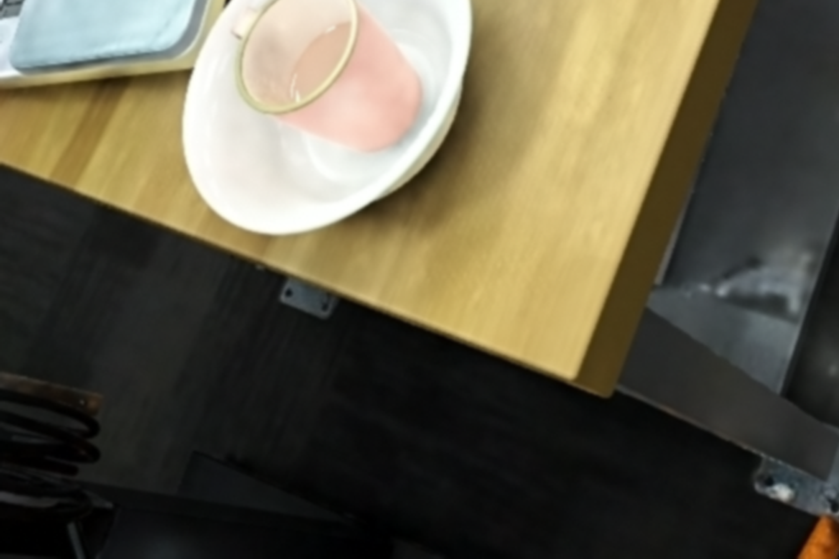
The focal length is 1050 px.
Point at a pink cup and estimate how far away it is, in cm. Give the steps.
Position in the image: (319, 71)
Edges: (261, 6), (389, 146)
Span in pixels = √((389 − 261)² + (146 − 6)²) = 190 px
Actual span ≈ 8.5 cm
Depth = focal length × actual span ÷ span in pixels = 1050 × 8.5 ÷ 190 = 47.0 cm
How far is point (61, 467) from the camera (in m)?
0.64
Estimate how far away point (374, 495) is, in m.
1.27
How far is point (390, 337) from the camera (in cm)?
134.9
